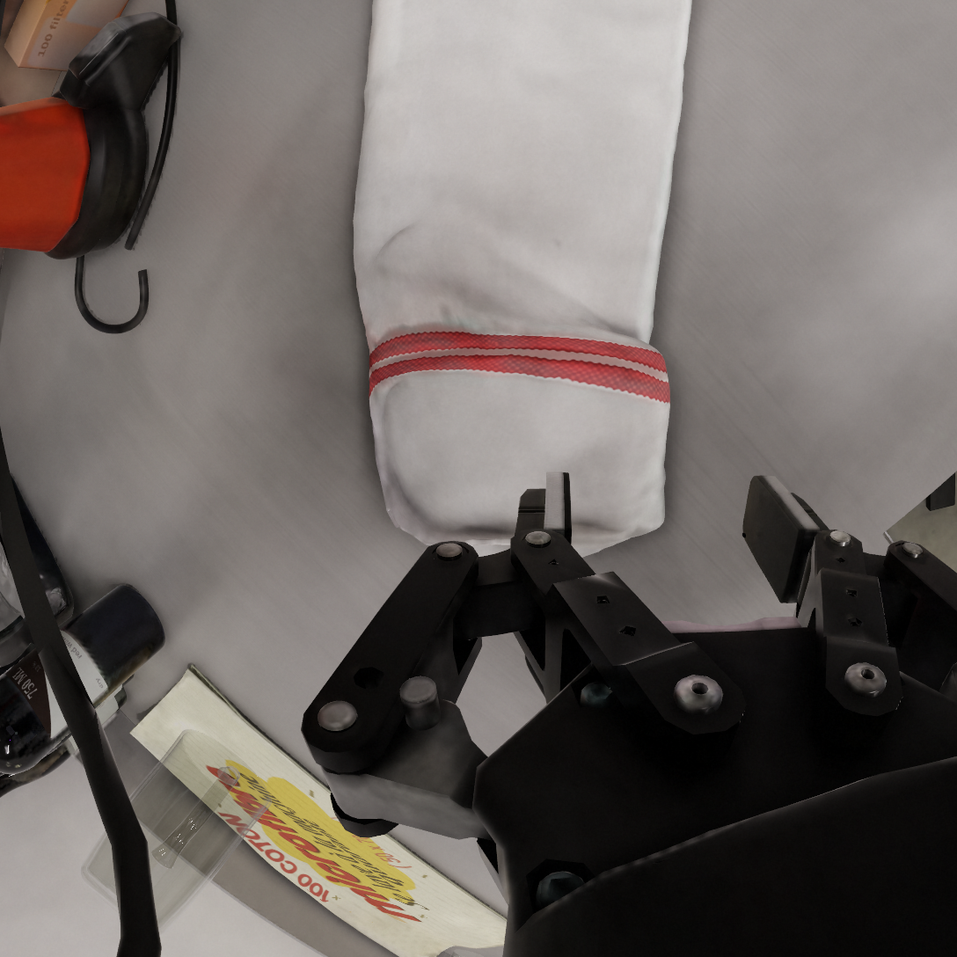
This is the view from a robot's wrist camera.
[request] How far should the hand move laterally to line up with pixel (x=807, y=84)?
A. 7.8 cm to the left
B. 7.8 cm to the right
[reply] B. 7.8 cm to the right
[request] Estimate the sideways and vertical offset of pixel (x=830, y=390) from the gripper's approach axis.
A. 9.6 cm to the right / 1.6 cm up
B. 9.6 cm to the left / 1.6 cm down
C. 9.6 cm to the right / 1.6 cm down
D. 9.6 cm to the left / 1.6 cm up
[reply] A. 9.6 cm to the right / 1.6 cm up
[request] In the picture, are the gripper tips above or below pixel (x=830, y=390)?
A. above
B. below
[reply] B. below
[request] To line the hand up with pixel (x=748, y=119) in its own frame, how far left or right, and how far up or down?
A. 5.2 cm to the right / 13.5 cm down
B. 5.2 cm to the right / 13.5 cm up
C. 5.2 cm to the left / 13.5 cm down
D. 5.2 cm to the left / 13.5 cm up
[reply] B. 5.2 cm to the right / 13.5 cm up
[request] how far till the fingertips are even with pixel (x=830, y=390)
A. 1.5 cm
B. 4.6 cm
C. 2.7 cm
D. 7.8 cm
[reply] D. 7.8 cm
